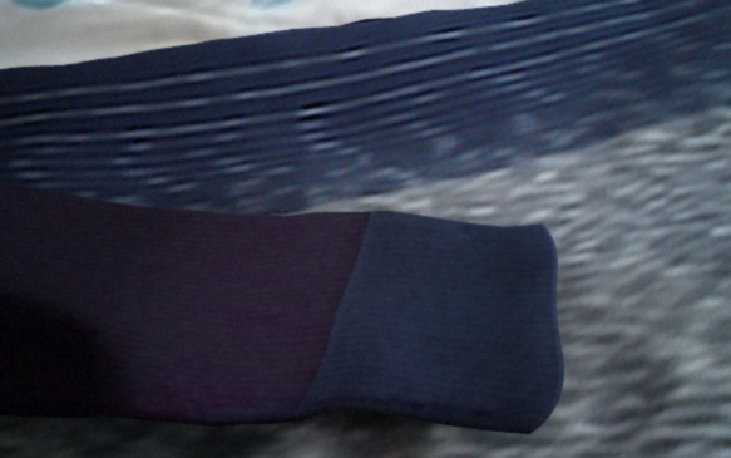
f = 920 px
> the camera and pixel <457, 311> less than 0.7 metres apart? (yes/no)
yes
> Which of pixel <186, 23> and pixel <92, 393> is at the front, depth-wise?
pixel <92, 393>
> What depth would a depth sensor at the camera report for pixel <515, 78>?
about 0.455 metres
